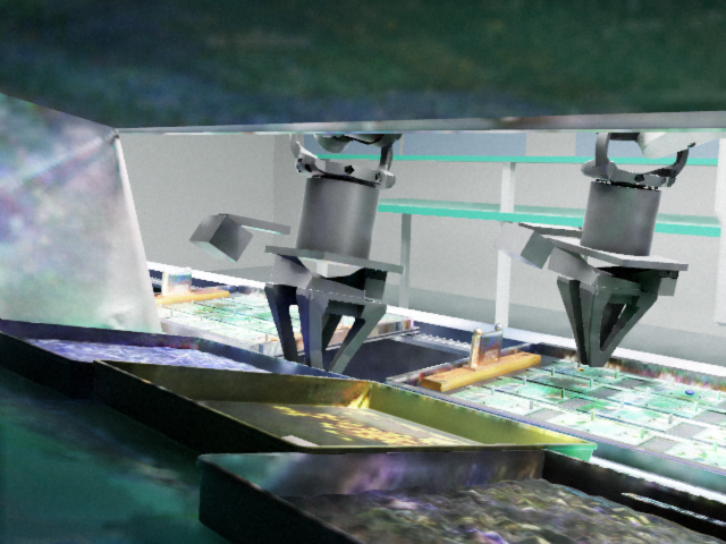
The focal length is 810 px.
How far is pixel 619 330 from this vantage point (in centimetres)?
67.9

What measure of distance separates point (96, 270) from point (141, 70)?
0.876 feet

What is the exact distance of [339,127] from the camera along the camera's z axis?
0.472 metres

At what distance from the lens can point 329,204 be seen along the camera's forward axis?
1.906 feet

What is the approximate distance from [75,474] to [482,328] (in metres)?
0.643

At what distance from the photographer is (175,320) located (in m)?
0.893

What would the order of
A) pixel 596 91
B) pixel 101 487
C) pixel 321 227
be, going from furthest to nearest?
pixel 321 227 > pixel 596 91 > pixel 101 487

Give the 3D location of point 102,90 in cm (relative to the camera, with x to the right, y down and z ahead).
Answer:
(-16.2, -11.3, 50.1)

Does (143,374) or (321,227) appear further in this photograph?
(321,227)

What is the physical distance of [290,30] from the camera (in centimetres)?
31.6

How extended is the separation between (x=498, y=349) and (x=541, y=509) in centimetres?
39.2

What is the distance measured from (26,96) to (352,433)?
13.77 inches

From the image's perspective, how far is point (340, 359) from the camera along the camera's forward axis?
1.945ft

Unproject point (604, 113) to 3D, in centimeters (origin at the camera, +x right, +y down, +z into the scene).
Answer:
(10.6, -7.0, 35.5)

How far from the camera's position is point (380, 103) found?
409 mm

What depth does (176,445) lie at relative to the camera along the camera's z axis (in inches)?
13.27

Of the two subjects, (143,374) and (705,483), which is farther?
(705,483)
